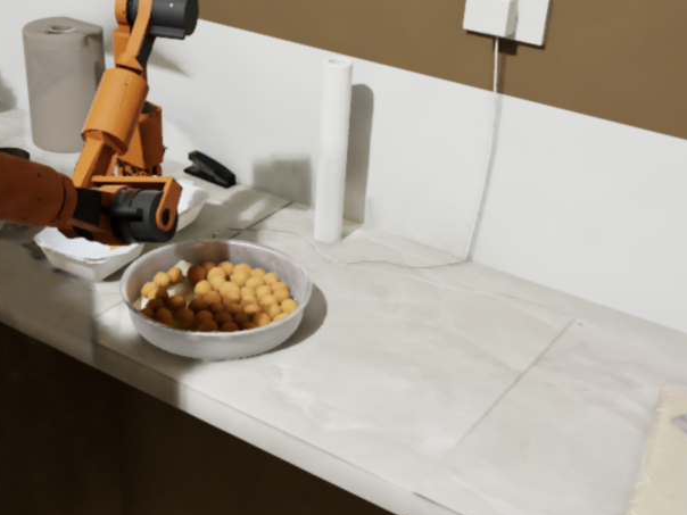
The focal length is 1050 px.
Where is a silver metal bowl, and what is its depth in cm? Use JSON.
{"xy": [229, 341], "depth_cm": 138.4}
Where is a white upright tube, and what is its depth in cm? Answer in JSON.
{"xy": [334, 130], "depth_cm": 159.7}
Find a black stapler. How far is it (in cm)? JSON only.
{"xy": [210, 168], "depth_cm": 187.6}
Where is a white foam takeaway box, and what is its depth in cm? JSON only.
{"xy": [80, 263], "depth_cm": 155.2}
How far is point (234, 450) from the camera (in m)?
2.243
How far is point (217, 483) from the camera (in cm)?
232.7
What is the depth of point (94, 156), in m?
1.257
